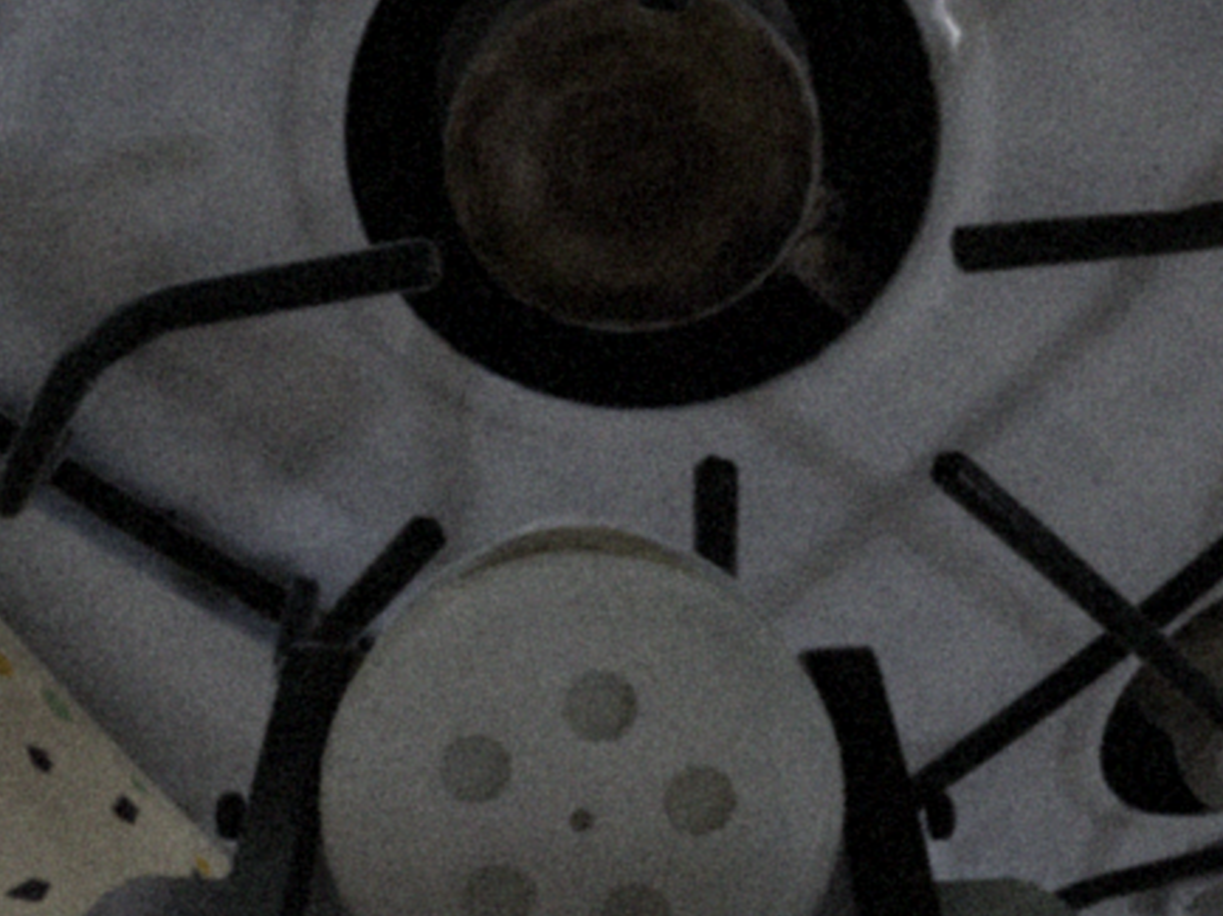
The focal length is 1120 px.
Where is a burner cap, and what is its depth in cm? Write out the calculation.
Pixel: (703, 170)
Edges: (453, 208), (811, 89)
Apparent size = √((811 − 453)² + (208 − 89)²) = 377 px
Real size ≈ 5.9 cm
Depth = focal length × real size / apparent size = 1120 × 5.9 / 377 = 17.5 cm
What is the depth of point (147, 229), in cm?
19.3
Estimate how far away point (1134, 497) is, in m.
0.227
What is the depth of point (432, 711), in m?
0.078
